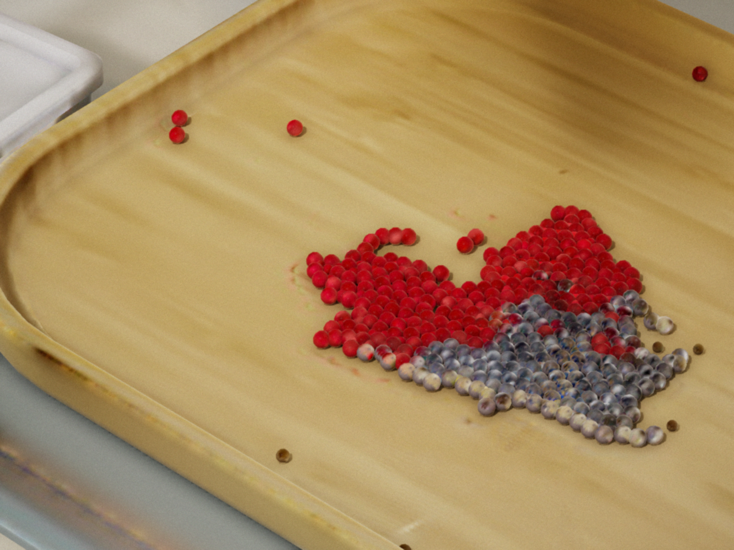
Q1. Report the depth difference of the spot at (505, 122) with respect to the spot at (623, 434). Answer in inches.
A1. Approximately 3.9 in

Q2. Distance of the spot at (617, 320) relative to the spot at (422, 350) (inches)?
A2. Approximately 1.9 in

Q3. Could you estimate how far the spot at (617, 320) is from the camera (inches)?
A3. Approximately 26.2 in

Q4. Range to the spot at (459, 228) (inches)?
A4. Approximately 27.5 in

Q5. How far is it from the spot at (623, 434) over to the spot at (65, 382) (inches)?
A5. Approximately 5.0 in

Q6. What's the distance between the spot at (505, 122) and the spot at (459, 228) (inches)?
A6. Approximately 1.8 in

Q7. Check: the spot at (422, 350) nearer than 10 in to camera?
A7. No

